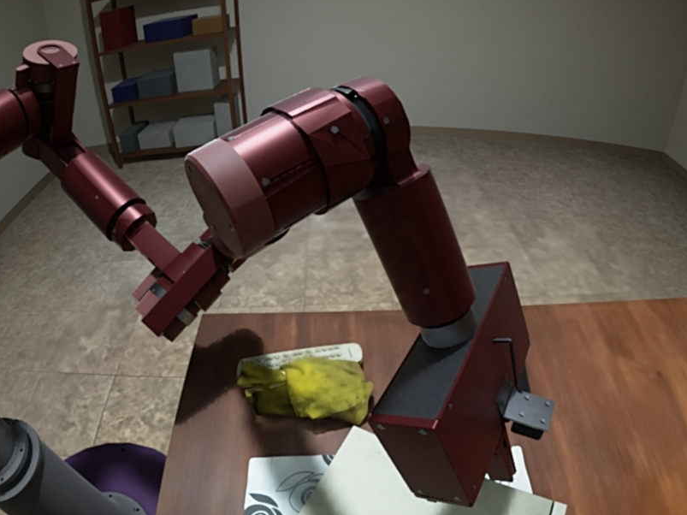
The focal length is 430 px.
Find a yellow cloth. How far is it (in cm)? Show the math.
Position in the image: (279, 396)
Endpoints: (238, 381), (370, 394)
Apparent size = √((370 − 238)² + (394 − 381)²) = 133 px
Physical size ≈ 17.3 cm
Depth = focal length × physical size ÷ apparent size = 430 × 17.3 ÷ 133 = 55.9 cm
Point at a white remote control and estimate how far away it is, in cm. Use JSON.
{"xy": [278, 360], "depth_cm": 57.2}
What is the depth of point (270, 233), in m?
0.183
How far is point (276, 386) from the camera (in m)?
0.537
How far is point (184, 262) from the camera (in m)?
0.479
